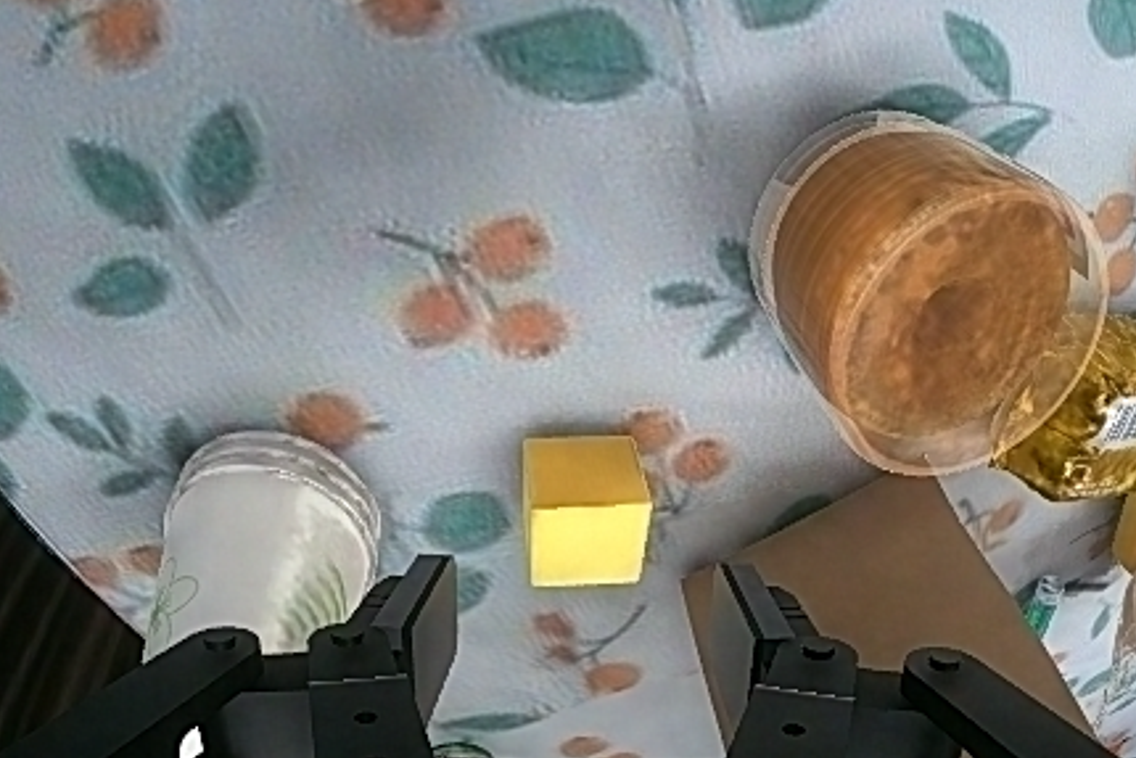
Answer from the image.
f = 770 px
> Using depth, how far is the paper cup at column 265, row 455 from the yellow block at column 574, row 526 (cm)? Number only.
9.9
> Planning a pinch grasp: is the yellow block at column 574, row 526 narrower than the 9.1 centimeters finger gap?
Yes.
> Please report the distance between the lens and the yellow block at column 574, row 526. Give it in cm. Number only.
22.5
